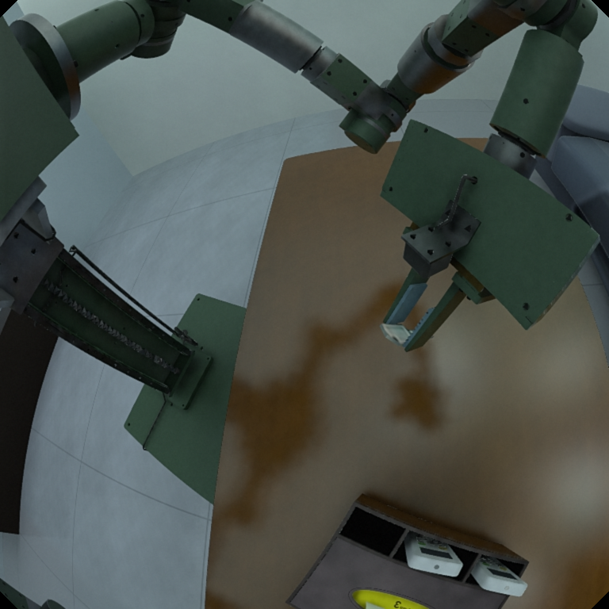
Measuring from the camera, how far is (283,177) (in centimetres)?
79.7

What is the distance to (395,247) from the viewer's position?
548 mm

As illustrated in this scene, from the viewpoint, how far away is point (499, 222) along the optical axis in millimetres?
138

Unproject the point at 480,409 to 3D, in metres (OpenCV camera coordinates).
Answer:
(0.259, 0.155, 0.351)

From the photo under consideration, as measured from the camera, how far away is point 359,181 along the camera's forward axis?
691mm

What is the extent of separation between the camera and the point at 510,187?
0.416ft

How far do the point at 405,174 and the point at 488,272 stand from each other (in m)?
0.096

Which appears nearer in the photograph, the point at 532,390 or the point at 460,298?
the point at 460,298

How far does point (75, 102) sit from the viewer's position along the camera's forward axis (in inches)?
7.32

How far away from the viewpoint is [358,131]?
360mm

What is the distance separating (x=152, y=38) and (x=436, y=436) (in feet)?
2.364

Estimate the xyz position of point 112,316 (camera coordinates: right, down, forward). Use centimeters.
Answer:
(-41.8, 2.7, 53.4)

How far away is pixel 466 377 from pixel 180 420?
0.688 metres

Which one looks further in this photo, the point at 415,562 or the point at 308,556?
the point at 308,556

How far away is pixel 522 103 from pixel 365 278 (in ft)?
1.417

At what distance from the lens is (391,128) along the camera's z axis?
36.4cm

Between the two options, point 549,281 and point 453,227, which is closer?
point 549,281
